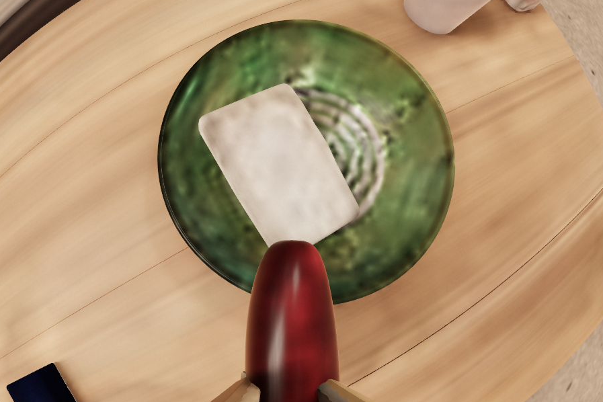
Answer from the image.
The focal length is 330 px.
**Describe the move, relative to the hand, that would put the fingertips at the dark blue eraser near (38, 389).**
Left by 218 millimeters, down by 72 millimeters, forward by 50 millimeters

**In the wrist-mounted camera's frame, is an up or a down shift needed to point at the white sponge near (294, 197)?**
Up

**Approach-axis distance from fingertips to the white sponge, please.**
72 millimeters

